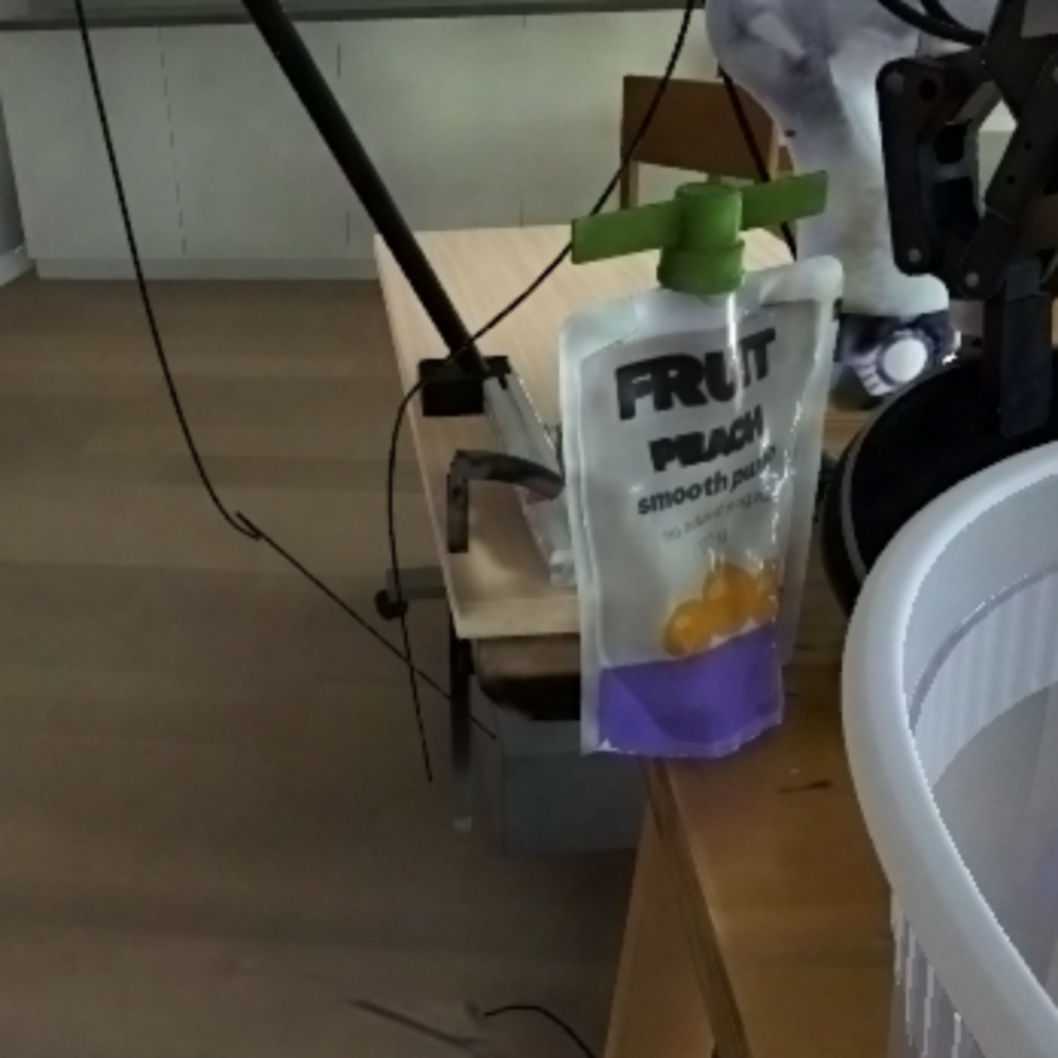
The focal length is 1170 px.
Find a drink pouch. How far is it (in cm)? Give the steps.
Location: (676, 542)
Edge pixels: (700, 294), (700, 756)
Size in the image = 756 - 294 = 462 px
Real size ~ 10.6 cm
Depth = focal length * real size / size in the image = 1170 * 10.6 / 462 = 26.8 cm
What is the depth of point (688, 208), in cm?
23.6
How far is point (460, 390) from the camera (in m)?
1.125
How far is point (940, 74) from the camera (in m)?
0.311
